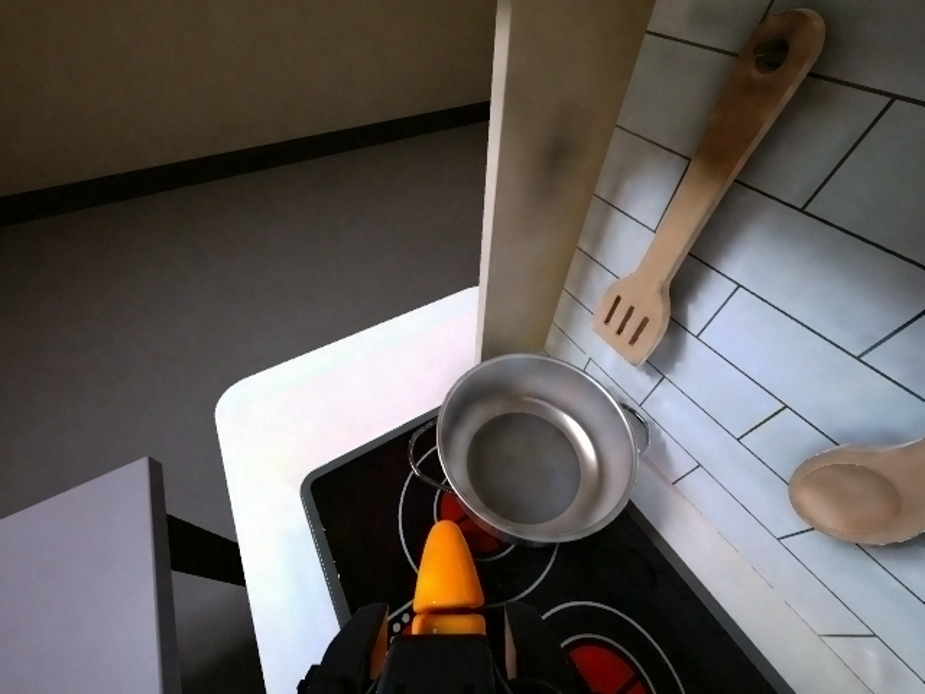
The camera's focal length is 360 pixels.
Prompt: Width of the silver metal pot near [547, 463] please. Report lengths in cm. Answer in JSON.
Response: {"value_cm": 11.9}

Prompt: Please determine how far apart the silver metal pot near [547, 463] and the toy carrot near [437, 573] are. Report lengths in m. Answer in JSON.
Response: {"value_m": 0.108}

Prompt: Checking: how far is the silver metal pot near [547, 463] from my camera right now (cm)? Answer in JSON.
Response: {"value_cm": 25.6}

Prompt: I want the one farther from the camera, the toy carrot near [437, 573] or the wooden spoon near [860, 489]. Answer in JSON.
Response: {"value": "toy carrot"}

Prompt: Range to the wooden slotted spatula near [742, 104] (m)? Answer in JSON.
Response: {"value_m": 0.121}

